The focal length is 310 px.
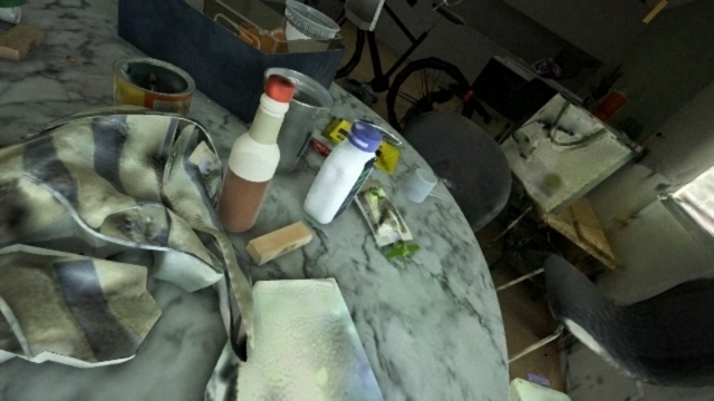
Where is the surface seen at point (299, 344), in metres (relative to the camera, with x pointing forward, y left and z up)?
(0.280, 0.051, -0.128)

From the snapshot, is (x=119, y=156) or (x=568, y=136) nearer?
(x=119, y=156)

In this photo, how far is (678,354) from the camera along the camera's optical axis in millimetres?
1032

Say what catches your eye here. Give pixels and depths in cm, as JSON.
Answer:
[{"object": "crumpled striped cloth", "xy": [93, 181], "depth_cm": 24.5}, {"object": "brown sauce bottle", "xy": [248, 153], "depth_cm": 28.8}, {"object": "chair", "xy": [678, 334], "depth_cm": 108.0}, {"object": "food pouch", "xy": [383, 218], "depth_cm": 46.3}]

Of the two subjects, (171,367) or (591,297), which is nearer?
(171,367)

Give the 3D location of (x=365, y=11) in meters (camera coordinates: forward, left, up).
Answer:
(0.576, -0.015, 0.346)

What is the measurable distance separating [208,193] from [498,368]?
396 mm

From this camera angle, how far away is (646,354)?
42.72 inches

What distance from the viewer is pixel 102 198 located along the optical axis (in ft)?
0.782

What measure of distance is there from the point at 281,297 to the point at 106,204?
164 mm

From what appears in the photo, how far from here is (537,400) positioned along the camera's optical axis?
113.3 cm

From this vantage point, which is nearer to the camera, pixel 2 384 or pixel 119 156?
pixel 2 384

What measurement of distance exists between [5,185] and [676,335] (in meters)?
1.668

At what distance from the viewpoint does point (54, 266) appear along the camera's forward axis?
0.222 meters

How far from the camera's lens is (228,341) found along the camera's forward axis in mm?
258

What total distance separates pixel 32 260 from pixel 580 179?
6.131 feet

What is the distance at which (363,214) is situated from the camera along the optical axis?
484 mm

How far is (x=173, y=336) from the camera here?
25.4cm
